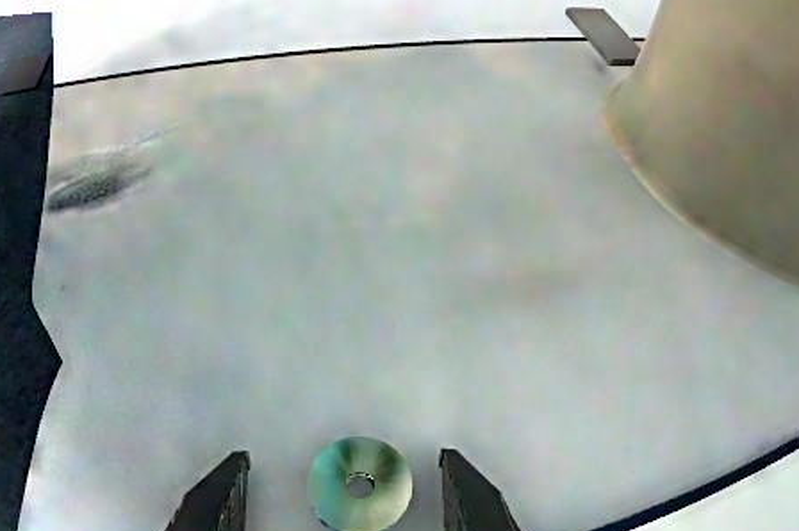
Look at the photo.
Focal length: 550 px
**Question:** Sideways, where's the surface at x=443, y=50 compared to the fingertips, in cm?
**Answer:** Right by 3.6 centimeters

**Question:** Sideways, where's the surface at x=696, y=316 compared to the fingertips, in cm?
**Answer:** Right by 9.6 centimeters

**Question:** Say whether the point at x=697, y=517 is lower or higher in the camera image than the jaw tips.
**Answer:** Lower

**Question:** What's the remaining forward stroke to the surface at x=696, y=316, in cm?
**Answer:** 3.2 centimeters

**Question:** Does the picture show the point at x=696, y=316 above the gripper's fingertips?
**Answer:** Yes

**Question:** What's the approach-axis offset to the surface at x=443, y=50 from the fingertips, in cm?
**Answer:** 14.4 centimeters

